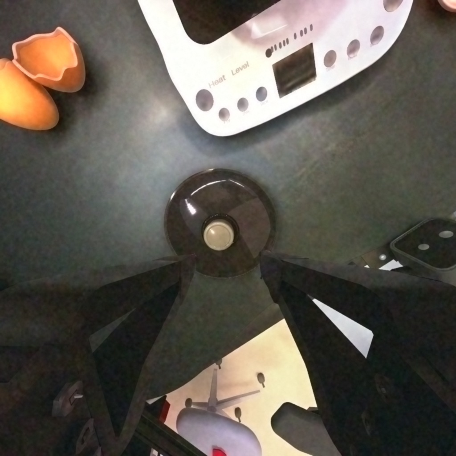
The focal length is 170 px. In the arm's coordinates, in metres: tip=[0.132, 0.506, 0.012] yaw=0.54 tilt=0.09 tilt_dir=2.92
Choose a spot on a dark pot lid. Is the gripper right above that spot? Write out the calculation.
Dark pot lid: at (248, 217)
Where the gripper would land: (230, 240)
Error right in the image: about 0.016 m
Error up in the image: about 0.017 m
Image right, in the arm's axes = (cos(yaw), sin(yaw)) = (cos(0.54), sin(0.54)) = (0.858, 0.514)
Image up, in the arm's axes = (-sin(yaw), cos(yaw)) = (-0.514, 0.858)
Move = error right * image right + error up * image up = 0.016 * (0.858, 0.514) + 0.017 * (-0.514, 0.858) = (0.005, 0.023) m
Goal = tip + move = (0.132, 0.506) + (0.005, 0.023) = (0.137, 0.529) m
Length of the move = sqrt(0.005^2 + 0.023^2) = 0.024 m
Lined up (within 0.02 m)? 0.024 >= 0.02, so no
